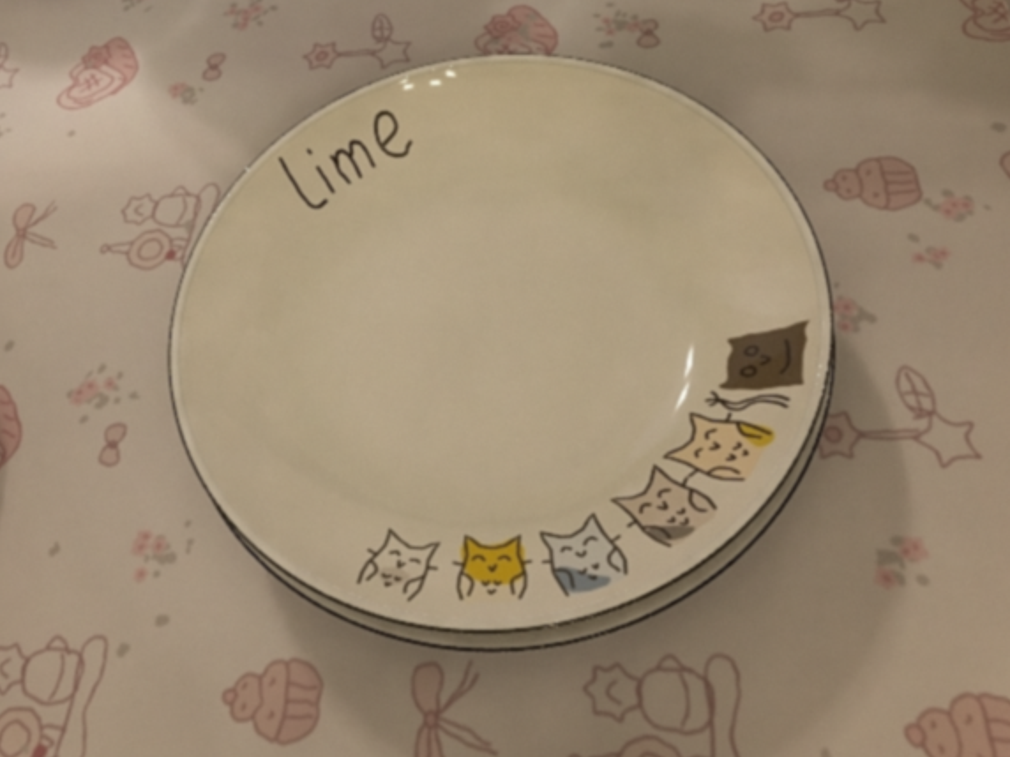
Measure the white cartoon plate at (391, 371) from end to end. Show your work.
Actual size ~ 20.2 cm
Edge pixels: (169, 343), (833, 343)
Size in the image = 833 - 169 = 664 px
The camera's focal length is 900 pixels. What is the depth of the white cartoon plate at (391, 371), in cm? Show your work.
Depth = focal length * actual size / size in the image = 900 * 20.2 / 664 = 27.4 cm
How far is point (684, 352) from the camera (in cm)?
28.4
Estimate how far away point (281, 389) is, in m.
0.30
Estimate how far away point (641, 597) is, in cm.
22.8
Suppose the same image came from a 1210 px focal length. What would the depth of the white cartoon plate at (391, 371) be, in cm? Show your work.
Depth = focal length * actual size / size in the image = 1210 * 20.2 / 664 = 36.8 cm
